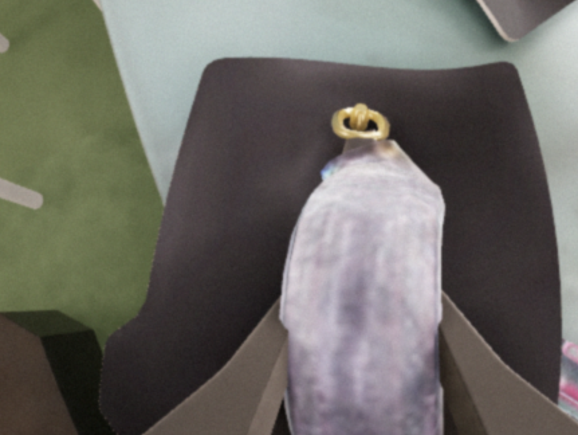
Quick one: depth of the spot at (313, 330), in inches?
approximately 3.4 in

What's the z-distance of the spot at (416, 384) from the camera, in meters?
approximately 0.083 m

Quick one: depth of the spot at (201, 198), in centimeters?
approximately 16.0 cm

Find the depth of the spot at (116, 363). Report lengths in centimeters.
approximately 14.1 cm

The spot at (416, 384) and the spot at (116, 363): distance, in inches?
approximately 3.6 in

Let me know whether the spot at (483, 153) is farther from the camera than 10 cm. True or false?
true

